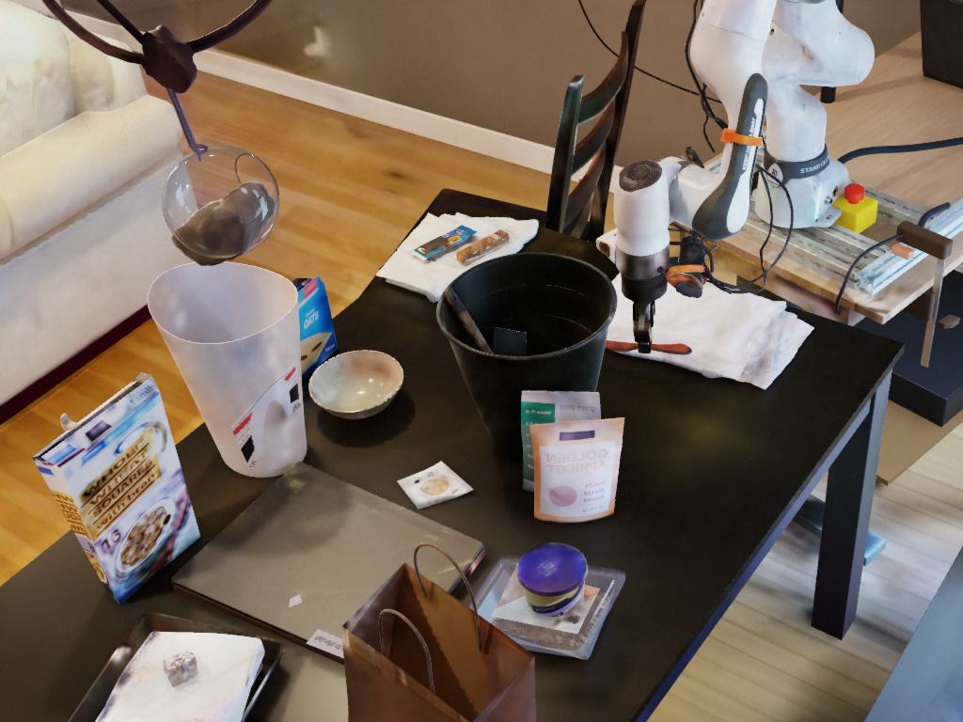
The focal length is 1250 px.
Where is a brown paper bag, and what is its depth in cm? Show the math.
Location: (396, 651)
Opposite edges: (342, 632), (503, 632)
Size in the image = 503 − 342 = 161 px
Physical size ≈ 19.1 cm
Distance from the camera = focal length × physical size / size in the image = 1250 × 19.1 / 161 = 148.3 cm
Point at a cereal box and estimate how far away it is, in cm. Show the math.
Location: (121, 502)
Opposite edges: (68, 522), (179, 460)
Size in the image = √((179 − 68)² + (522 − 460)²) = 127 px
Physical size ≈ 18.2 cm
Distance from the camera = focal length × physical size / size in the image = 1250 × 18.2 / 127 = 179.1 cm
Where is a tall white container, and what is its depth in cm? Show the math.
Location: (241, 381)
Opposite edges: (180, 372), (300, 365)
Size in the image = √((300 − 180)² + (372 − 365)²) = 120 px
Physical size ≈ 18.8 cm
Distance from the camera = focal length × physical size / size in the image = 1250 × 18.8 / 120 = 195.8 cm
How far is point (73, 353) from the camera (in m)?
3.510
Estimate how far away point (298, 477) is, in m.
2.047
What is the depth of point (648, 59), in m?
3.702
